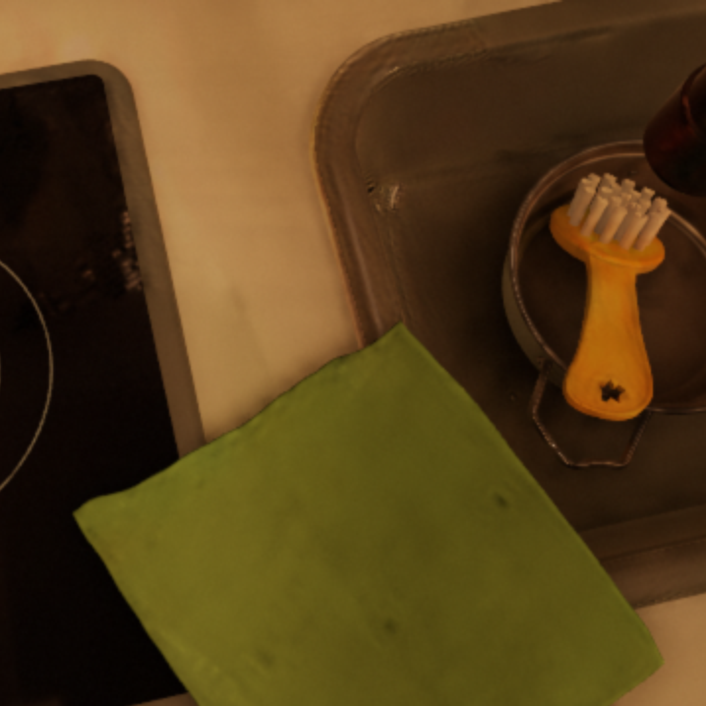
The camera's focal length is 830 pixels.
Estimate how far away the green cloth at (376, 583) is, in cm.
21.3
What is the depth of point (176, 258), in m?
0.25
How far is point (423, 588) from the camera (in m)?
0.21
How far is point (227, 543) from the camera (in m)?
0.22
